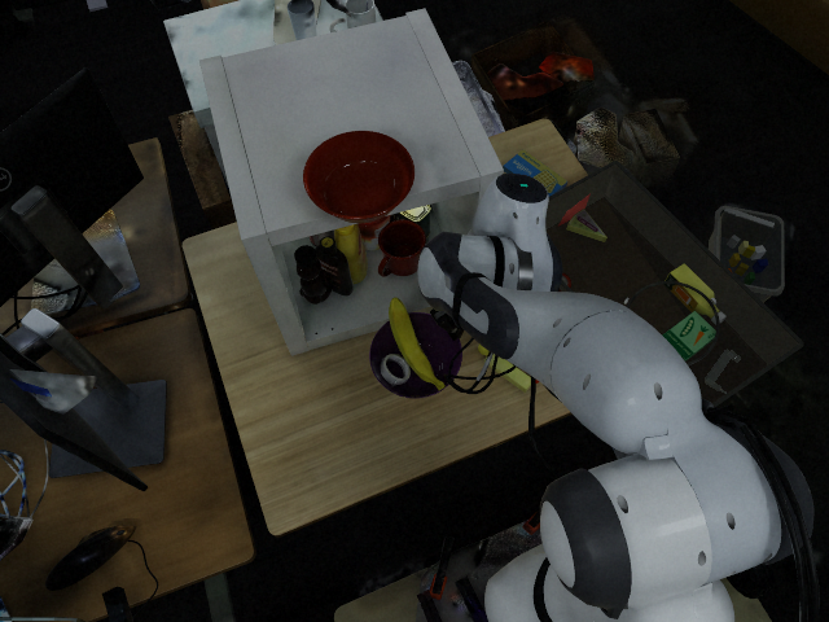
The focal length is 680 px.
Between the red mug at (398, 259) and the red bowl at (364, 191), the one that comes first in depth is the red bowl.
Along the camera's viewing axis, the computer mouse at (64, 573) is 1.27 m out.
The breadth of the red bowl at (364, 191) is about 0.15 m.
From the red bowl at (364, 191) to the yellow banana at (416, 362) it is 0.31 m.
